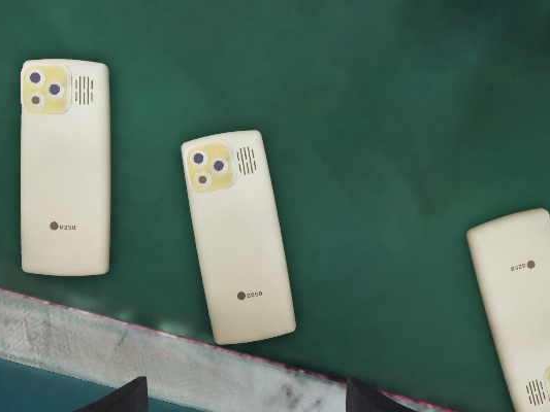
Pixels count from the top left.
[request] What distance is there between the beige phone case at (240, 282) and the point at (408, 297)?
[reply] 11 cm
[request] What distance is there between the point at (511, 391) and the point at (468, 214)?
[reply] 12 cm
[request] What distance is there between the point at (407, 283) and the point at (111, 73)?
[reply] 23 cm
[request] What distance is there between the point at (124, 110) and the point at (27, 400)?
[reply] 20 cm
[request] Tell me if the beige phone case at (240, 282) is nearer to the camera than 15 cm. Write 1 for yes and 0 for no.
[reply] 0
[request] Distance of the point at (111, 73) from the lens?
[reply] 29 cm
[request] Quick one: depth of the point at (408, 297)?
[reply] 31 cm
